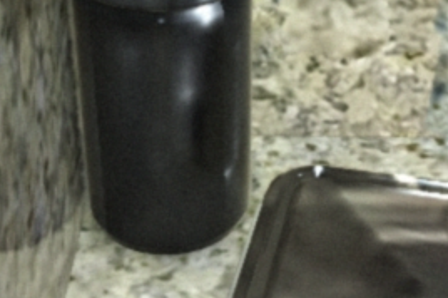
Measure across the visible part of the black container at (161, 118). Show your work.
Real size ≈ 6.3 cm
Opposite edges: (78, 70), (252, 70)
Size in the image = 252 - 78 = 174 px
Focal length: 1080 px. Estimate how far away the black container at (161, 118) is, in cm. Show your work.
Distance from the camera = focal length * real size / size in the image = 1080 * 6.3 / 174 = 39.1 cm
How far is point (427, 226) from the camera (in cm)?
34.2
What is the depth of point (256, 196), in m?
0.458
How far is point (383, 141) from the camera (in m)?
0.496
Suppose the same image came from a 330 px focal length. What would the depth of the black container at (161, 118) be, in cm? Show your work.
Distance from the camera = focal length * real size / size in the image = 330 * 6.3 / 174 = 11.9 cm
